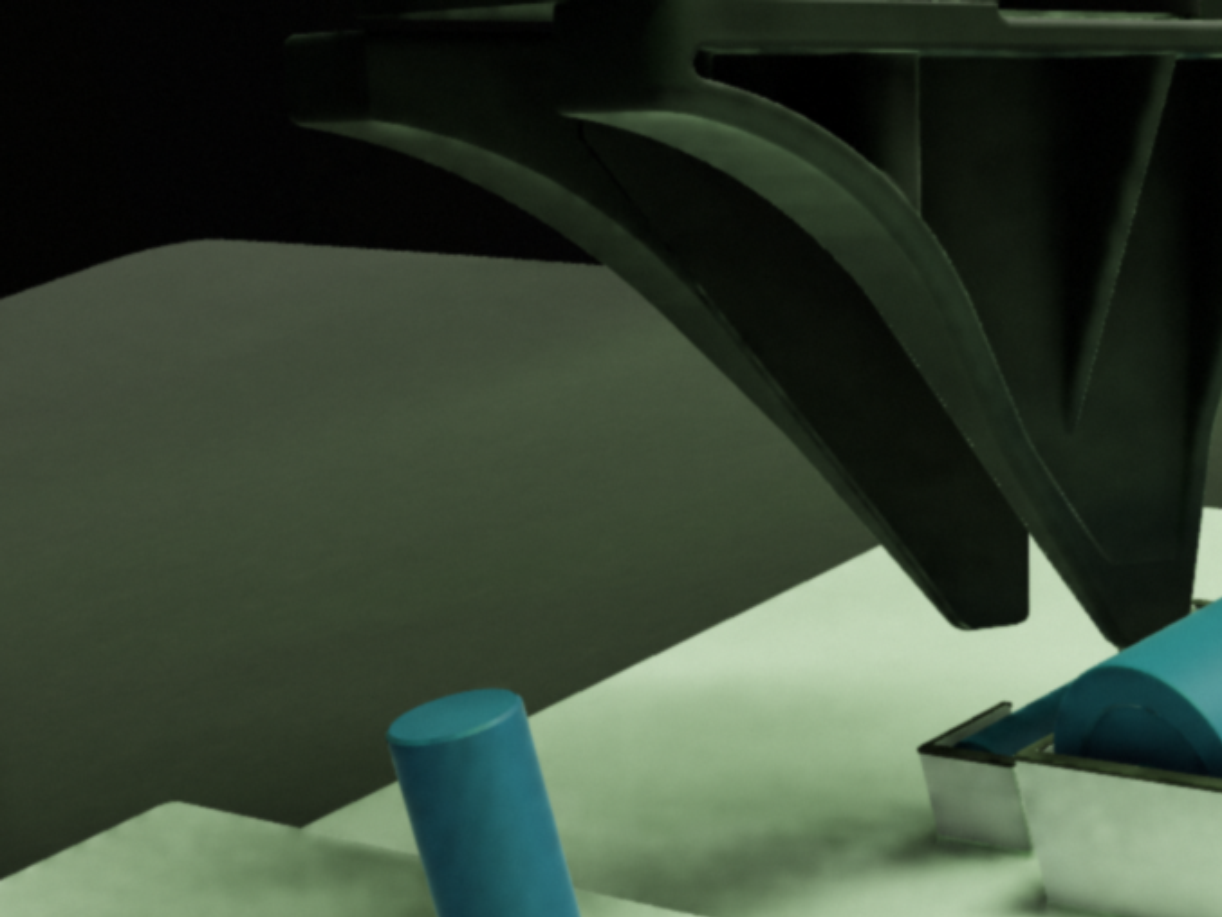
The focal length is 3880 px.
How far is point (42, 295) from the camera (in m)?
1.093
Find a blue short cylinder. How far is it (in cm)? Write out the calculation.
Pixel: (459, 789)
Edge pixels: (426, 877), (560, 839)
Span in the image = √((560 − 426)² + (877 − 839)²) = 139 px
Real span ≈ 1.6 cm
Depth = focal length × real span ÷ span in the image = 3880 × 1.6 ÷ 139 = 44.7 cm
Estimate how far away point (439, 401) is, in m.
0.851
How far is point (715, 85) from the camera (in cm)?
41.3
